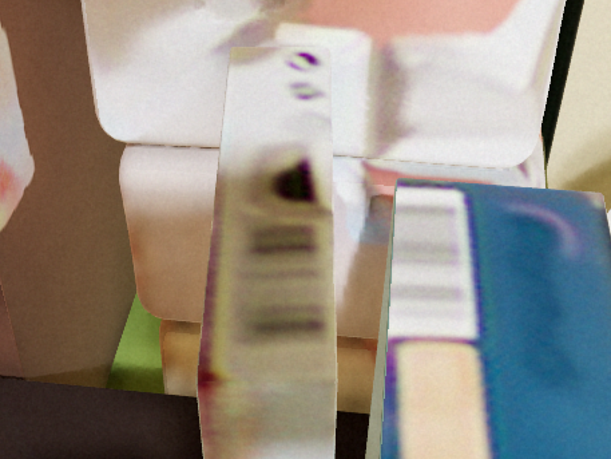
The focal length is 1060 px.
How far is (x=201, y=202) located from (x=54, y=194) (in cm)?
8.1

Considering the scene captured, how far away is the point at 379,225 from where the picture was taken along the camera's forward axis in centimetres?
24.2

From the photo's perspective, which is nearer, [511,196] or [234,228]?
[234,228]

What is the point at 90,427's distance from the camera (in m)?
0.28

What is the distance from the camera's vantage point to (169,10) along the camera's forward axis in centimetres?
21.4

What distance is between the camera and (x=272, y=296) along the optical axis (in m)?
0.15

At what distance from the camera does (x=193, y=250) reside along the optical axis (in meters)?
0.25

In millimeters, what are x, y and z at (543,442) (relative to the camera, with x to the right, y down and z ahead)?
(35, 31, 153)

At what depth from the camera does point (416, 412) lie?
0.515ft

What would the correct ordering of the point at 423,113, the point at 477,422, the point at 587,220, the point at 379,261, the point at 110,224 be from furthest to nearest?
the point at 110,224 > the point at 379,261 > the point at 423,113 > the point at 587,220 > the point at 477,422

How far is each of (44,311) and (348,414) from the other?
95 mm

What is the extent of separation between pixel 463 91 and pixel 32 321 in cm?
14.5

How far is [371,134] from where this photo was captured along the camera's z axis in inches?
9.05

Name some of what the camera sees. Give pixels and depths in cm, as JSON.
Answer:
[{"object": "white box", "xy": [261, 225], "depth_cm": 16.2}]

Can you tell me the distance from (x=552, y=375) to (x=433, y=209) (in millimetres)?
43

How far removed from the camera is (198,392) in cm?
14.1

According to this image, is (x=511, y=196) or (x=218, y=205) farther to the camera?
(x=511, y=196)

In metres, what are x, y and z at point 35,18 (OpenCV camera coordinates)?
(-0.071, -0.055, 0.277)
